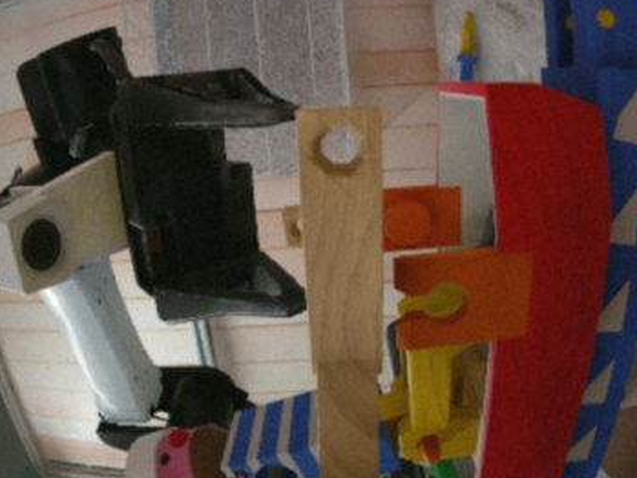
**Which is farther out, the boat at pixel (524, 354) or the surface at (188, 219)?**
That's the surface at (188, 219).

**Between the wooden stick at pixel (345, 256) and the surface at (188, 219), what's the distance, in m?**
Somewhere around 0.167 m.

**Say the depth of the surface at (617, 39). Answer in m.**
0.093 m.

**Hey, which is nearer the camera, the wooden stick at pixel (345, 256) or the surface at (168, 165)?**
Should be the wooden stick at pixel (345, 256).

**From the camera's point of view, is the surface at (537, 2) or the surface at (522, 44) farther away?**
The surface at (522, 44).

